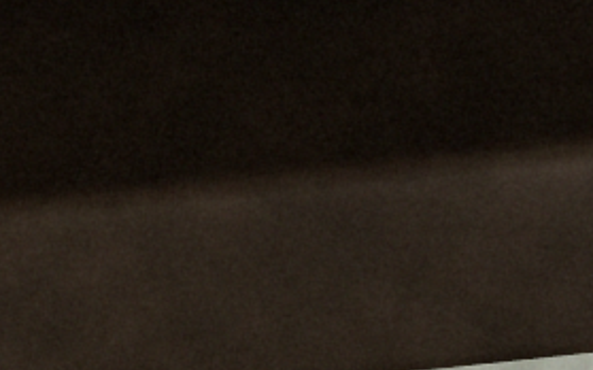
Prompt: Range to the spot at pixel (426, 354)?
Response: 112 mm.

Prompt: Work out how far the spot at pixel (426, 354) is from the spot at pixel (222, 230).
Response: 17 mm.

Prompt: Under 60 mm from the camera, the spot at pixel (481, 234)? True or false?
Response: False.

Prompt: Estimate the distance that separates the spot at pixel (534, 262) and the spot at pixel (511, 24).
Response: 23 mm.

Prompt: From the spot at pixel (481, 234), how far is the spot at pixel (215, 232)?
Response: 18 mm.

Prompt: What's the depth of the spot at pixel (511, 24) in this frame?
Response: 124 mm.

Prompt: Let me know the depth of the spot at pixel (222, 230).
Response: 107 mm.

